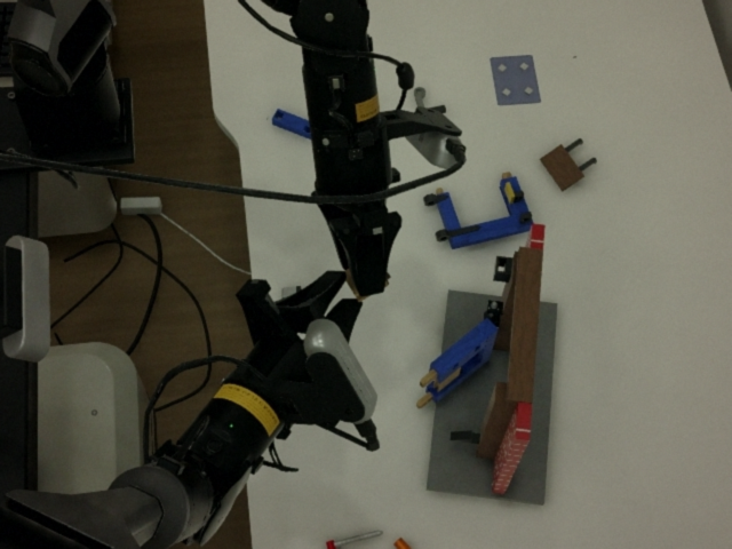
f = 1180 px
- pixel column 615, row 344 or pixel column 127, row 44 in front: pixel column 615, row 344
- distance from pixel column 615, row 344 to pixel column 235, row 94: 0.52 metres
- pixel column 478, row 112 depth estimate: 1.36 metres
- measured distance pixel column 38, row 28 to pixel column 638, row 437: 0.70 metres
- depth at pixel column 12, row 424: 1.09 metres
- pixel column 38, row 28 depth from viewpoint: 1.04 metres
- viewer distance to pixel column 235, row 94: 1.36 metres
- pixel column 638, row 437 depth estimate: 1.19 metres
